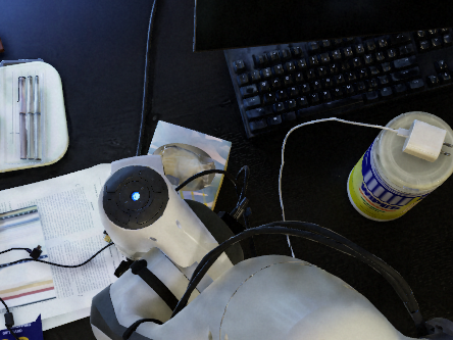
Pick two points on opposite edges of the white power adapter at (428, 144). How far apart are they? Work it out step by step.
True size: about 4.4 cm
Edges: (423, 159), (435, 126)
Apparent size = sqrt((435 - 423)^2 + (159 - 126)^2) = 35 px
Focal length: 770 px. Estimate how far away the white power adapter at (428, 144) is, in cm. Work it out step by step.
Distance = focal length * true size / apparent size = 770 * 4.4 / 35 = 96.8 cm
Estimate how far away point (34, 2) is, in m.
1.28
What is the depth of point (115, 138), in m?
1.24
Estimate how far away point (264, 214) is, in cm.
121.0
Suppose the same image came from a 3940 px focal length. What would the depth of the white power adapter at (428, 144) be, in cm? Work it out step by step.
Distance = focal length * true size / apparent size = 3940 * 4.4 / 35 = 495.3 cm
